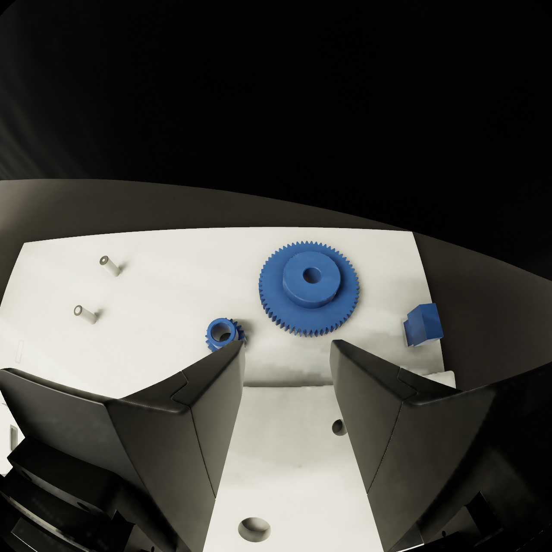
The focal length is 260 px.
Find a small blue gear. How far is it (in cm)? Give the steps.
Pixel: (236, 334)
Edge pixels: (206, 338), (242, 327)
Span in pixels = sqrt((242 - 206)^2 + (338 - 327)^2) = 38 px
True span: about 2.1 cm
Distance = focal length * true span / span in pixels = 260 * 2.1 / 38 = 14.4 cm
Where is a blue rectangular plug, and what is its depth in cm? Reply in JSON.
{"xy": [421, 325], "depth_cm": 12.9}
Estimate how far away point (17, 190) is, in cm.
24.6
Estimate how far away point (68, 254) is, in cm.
18.0
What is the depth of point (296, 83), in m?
0.398
